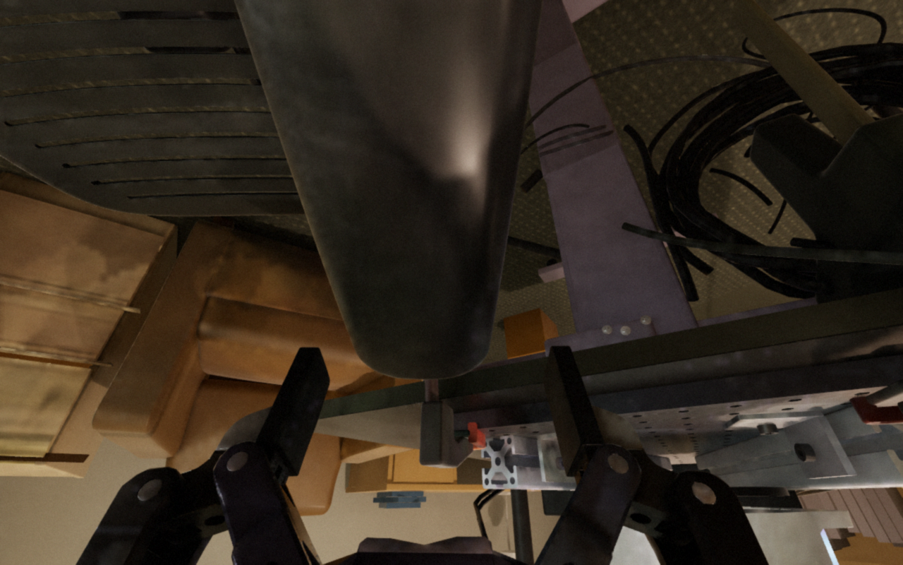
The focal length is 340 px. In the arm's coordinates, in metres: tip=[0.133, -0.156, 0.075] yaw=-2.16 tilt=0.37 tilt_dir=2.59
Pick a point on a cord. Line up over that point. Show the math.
Cord: pixel (845, 257)
Spot straight below the gripper: (437, 322)
Error right in the picture: about 0.183 m
Error up in the picture: about 0.010 m
Picture right, in the arm's axes = (cos(yaw), sin(yaw)) = (cos(-2.16), sin(-2.16)) = (-0.556, -0.831)
Picture up, in the arm's axes = (-sin(yaw), cos(yaw)) = (0.831, -0.556)
Move = error right * picture right + error up * picture up = 0.183 * (-0.556, -0.831) + 0.010 * (0.831, -0.556) = (-0.093, -0.158) m
New position = tip + move = (0.133, -0.156) + (-0.093, -0.158) = (0.040, -0.314) m
Length of the move = sqrt((-0.093)^2 + (-0.158)^2) = 0.183 m
Lined up before moving (within 0.02 m)? 0.183 >= 0.02, so no
